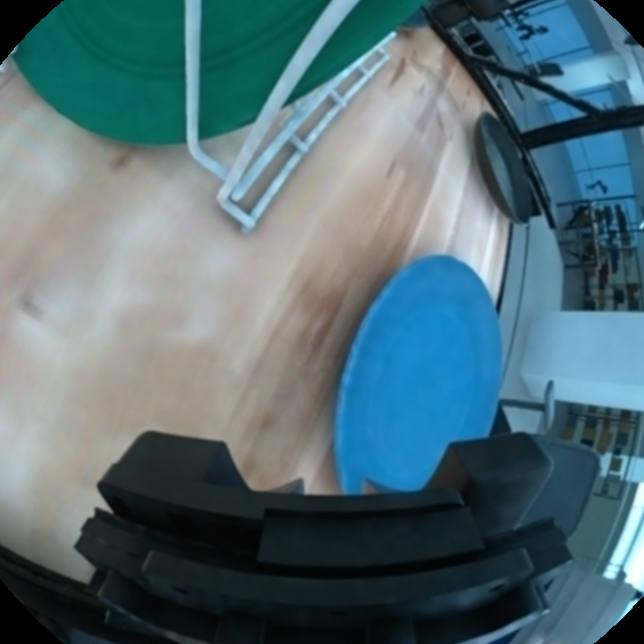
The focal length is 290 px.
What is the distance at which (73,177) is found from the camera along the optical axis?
4.04 inches

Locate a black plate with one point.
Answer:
[497,144]

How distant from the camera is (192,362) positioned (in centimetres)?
14.8

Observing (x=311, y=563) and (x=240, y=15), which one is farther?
(x=240, y=15)

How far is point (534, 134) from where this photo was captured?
1.301 feet

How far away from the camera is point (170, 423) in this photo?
140mm

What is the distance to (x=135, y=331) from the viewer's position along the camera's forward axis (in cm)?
13.0

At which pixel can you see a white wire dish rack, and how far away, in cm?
[193, 27], 4.6 cm

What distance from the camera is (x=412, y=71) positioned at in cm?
25.8

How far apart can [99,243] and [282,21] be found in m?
0.137

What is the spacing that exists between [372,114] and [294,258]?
0.171m

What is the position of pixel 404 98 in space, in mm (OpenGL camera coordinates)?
(91, 251, -245)

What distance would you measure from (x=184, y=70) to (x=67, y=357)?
0.160 meters

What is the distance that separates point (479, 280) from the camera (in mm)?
271

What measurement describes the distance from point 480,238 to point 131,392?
38.9 cm

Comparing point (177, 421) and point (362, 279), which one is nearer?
point (177, 421)

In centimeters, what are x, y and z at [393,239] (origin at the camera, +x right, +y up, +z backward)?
(6.0, 7.0, -23.0)

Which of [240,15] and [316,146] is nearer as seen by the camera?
[240,15]

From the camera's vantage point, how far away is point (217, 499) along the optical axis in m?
0.033
